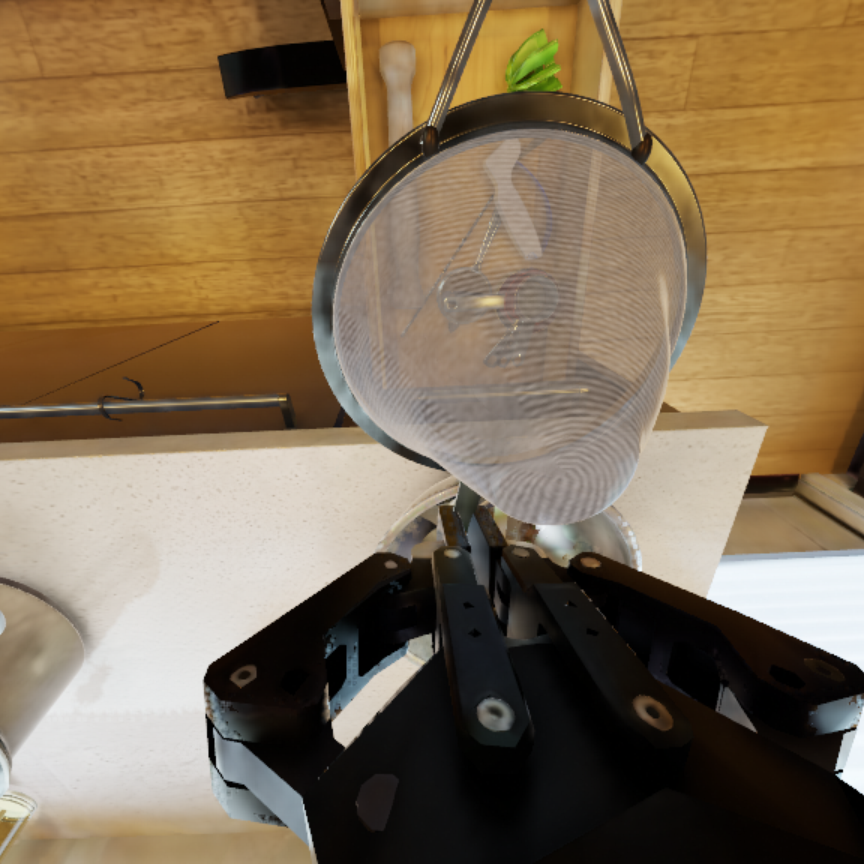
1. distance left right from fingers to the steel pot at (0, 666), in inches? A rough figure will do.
Left 14 inches
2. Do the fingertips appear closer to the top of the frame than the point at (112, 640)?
Yes
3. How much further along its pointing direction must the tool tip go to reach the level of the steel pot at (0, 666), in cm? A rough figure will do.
15 centimeters
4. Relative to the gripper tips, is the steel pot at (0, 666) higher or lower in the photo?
Lower
